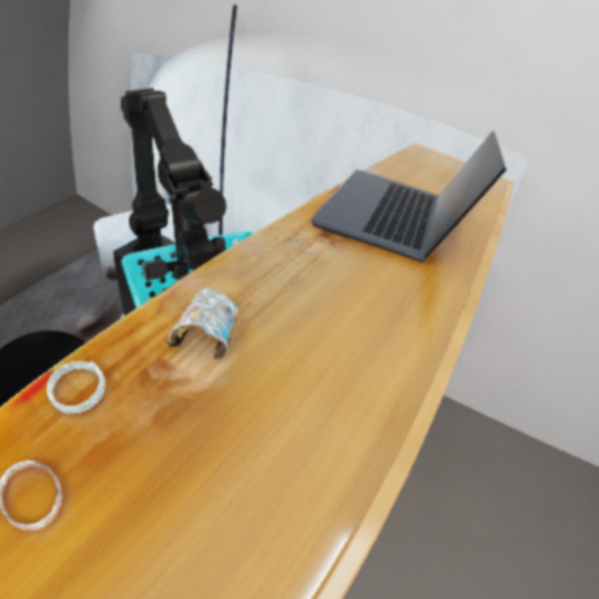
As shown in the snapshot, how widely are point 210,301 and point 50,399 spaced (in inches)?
8.40

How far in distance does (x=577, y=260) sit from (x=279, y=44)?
1506 mm

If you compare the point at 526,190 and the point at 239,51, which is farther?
the point at 239,51

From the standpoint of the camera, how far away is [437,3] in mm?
1057

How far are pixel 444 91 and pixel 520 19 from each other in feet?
1.285

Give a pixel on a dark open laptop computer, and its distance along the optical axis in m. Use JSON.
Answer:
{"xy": [360, 202], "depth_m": 0.788}

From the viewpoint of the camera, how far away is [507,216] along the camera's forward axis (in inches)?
52.24

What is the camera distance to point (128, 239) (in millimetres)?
1409

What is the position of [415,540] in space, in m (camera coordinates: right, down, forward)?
(0.434, 0.961, 1.330)

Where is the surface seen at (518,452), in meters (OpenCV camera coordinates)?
(1.070, 0.782, 1.673)

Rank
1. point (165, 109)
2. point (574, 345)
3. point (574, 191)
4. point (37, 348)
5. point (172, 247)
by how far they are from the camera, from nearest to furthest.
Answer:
1. point (165, 109)
2. point (172, 247)
3. point (37, 348)
4. point (574, 191)
5. point (574, 345)

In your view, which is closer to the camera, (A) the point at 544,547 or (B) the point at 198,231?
(B) the point at 198,231

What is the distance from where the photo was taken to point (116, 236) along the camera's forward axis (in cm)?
141.2

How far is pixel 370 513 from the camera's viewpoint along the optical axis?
328 millimetres

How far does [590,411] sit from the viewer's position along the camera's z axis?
4.890ft

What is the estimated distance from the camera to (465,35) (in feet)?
3.517

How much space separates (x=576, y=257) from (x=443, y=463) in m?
1.059

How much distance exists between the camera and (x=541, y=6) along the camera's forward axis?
87.1 cm

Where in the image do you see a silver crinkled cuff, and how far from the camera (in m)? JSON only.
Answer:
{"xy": [210, 312], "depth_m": 0.437}
